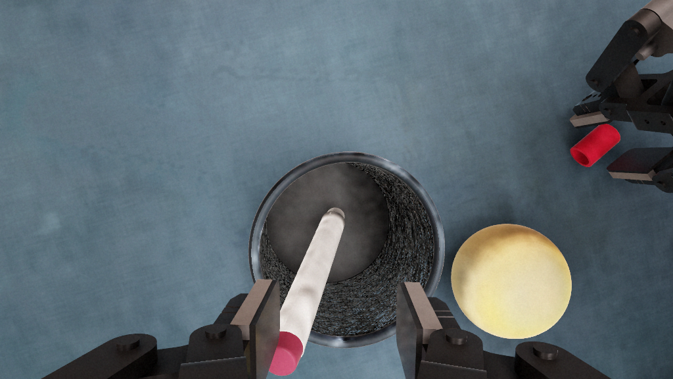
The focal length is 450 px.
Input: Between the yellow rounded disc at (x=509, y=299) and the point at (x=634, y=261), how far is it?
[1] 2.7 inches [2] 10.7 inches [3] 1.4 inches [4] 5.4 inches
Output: [4] 5.4 inches
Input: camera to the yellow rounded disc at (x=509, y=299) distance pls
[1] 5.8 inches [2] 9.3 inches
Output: [2] 9.3 inches
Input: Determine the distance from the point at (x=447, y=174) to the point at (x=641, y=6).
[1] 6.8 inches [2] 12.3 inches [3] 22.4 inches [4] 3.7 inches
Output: [1] 6.8 inches
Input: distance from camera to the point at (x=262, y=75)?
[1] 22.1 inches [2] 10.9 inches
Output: [2] 10.9 inches
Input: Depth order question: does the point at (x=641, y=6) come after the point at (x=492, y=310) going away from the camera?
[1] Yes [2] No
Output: [1] Yes
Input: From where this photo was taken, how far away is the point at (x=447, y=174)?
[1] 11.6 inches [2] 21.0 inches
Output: [1] 11.6 inches
